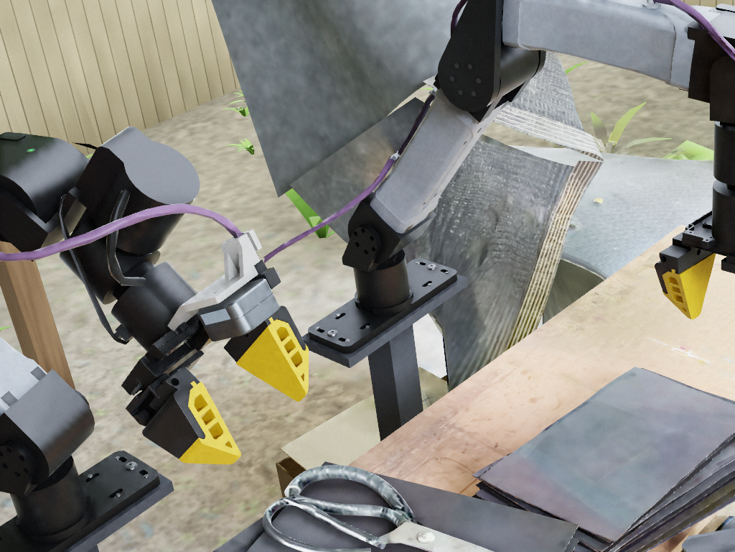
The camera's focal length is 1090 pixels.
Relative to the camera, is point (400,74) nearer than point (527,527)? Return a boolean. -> false
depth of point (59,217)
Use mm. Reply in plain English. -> The camera is 779 millimetres from point (59,217).
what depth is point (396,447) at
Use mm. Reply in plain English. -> About 1094 millimetres from the camera.
